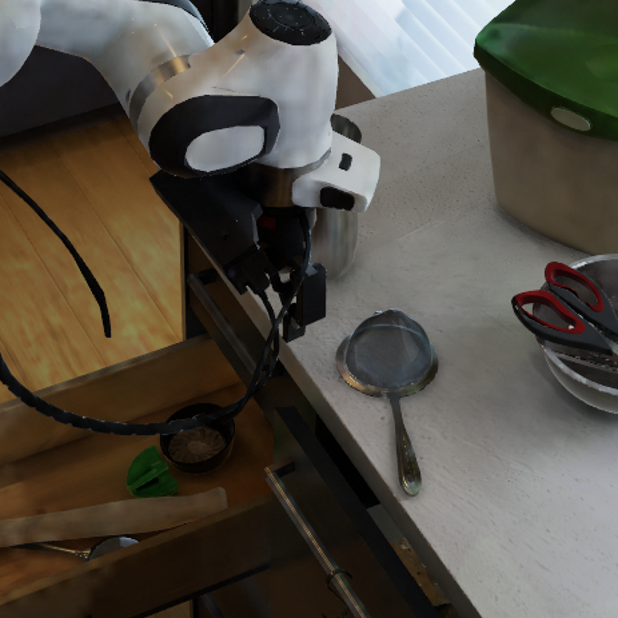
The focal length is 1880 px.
Now find how far the mesh strainer seen at 407,353 is from the red handled scissors seen at 597,317. 0.19 metres
Give the depth of the compost bin seen at 611,124 relative to the camera. 1.85 metres
Camera distance of the mesh strainer seen at 407,353? 1.84 metres
How far is the surface at 40,522 from where the picture was taken? 2.09 metres
Are the camera and the surface at 427,203 separated by more than 4 metres? (Y/N) N
